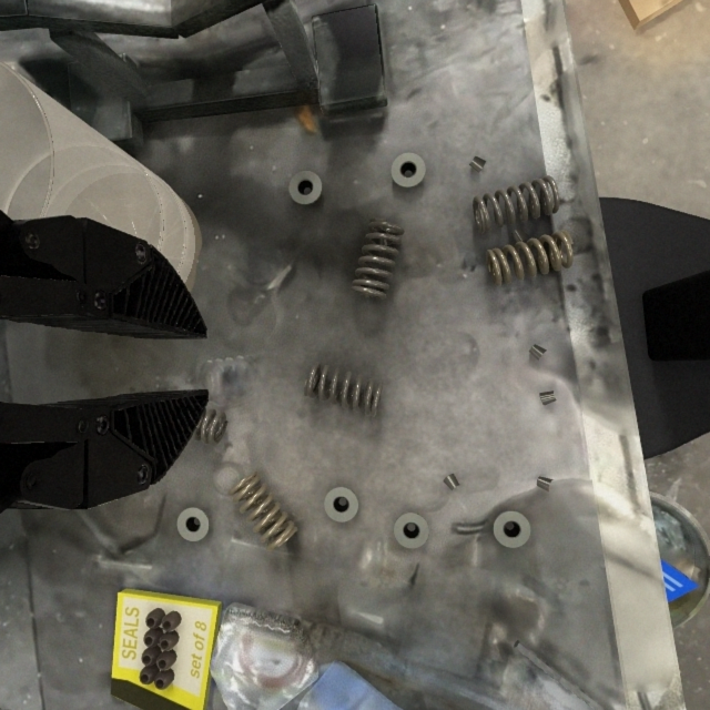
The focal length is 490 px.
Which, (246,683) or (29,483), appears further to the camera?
(246,683)

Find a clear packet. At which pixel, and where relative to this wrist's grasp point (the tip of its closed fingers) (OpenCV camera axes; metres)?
[256,648], offset (0.000, 0.204, 0.155)

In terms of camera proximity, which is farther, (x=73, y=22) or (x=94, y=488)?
(x=73, y=22)

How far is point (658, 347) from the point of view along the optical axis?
96.6 centimetres

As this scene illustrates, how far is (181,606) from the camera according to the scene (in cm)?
36.4

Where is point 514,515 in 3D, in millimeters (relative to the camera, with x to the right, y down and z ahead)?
(110, 110, 336)

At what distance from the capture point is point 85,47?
0.304 m

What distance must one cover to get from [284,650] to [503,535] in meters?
0.174

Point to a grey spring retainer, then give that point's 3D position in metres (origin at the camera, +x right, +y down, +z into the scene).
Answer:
(414, 162), at (0.043, -0.138, 0.351)

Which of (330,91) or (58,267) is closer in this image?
(58,267)

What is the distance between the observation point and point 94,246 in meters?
0.124

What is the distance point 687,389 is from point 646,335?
136 millimetres

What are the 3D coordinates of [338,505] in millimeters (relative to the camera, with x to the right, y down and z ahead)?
(-12, 110, 358)

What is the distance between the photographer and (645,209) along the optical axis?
1018 mm

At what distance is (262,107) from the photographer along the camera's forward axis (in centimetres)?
37.1

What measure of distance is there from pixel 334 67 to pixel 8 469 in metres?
0.345

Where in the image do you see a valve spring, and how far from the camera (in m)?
[378,224], 0.336 m

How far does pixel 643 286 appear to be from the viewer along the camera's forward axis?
39.96 inches

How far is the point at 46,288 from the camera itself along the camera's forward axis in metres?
0.107

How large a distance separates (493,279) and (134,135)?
0.290 meters
